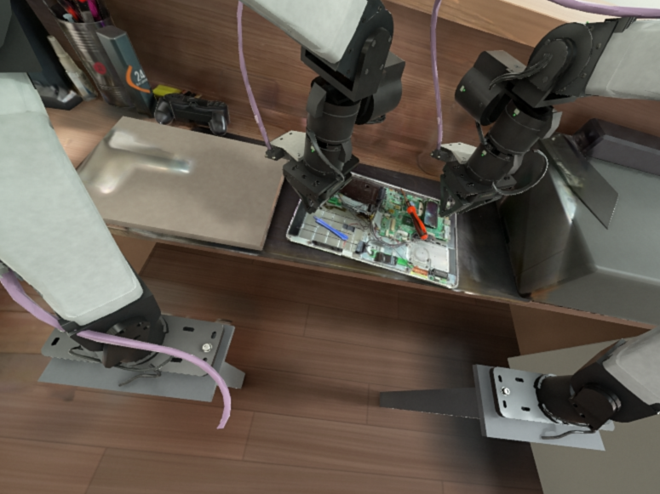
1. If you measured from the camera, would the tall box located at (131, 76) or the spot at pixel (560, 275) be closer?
The spot at pixel (560, 275)
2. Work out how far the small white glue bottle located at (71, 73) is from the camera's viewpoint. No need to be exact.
57 cm
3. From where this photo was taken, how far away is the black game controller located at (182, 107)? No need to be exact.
58 cm
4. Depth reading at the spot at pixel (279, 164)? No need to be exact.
56 cm
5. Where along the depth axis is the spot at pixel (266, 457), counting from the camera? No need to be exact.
91 cm
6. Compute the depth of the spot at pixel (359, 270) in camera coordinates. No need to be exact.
49 cm
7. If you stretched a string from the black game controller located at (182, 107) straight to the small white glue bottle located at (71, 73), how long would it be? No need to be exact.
22 cm
